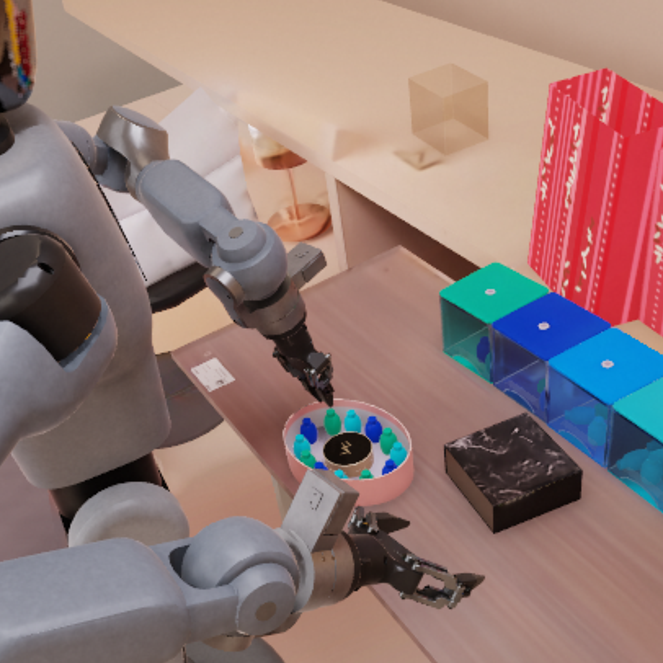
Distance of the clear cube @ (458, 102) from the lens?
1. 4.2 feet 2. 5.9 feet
2. 5.9 feet
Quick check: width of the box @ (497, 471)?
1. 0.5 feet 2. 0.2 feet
1. 0.5 feet
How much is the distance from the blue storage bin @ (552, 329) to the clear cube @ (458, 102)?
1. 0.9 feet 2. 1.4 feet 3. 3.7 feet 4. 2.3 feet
4. 2.3 feet
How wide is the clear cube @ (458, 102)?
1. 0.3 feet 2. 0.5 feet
2. 0.5 feet
